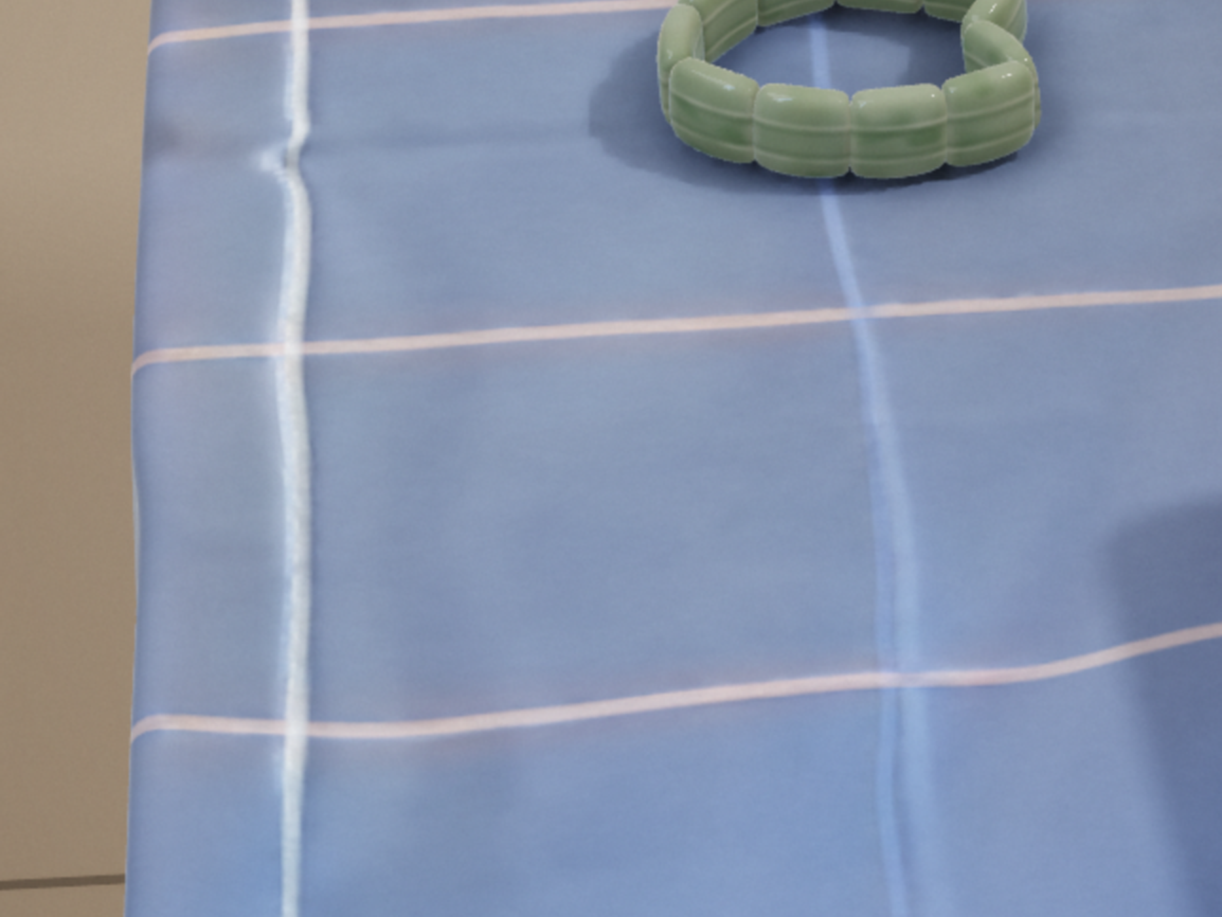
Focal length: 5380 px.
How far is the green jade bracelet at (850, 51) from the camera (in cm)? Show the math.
Physical size ≈ 7.0 cm
Endpoints: (657, 51), (1024, 51)
Size in pixels = 1024 - 657 = 367 px
Distance = focal length · physical size / size in pixels = 5380 · 7.0 / 367 = 102.6 cm
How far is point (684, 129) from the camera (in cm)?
103.2
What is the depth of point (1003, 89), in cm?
102.1
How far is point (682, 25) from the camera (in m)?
1.034
